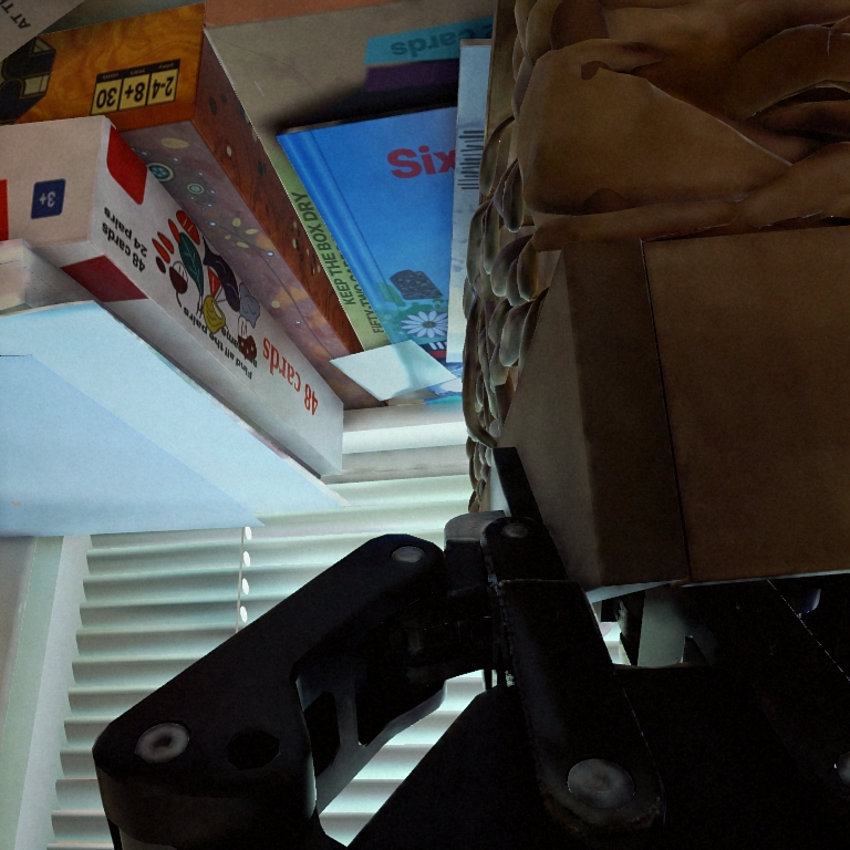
The gripper's remaining advance to be level with the thin flat slab at (x=259, y=437) is 195mm.
The forward offset of the light blue rectangular slab at (x=90, y=361) from the gripper's fingertips along the approach axis is 123mm.
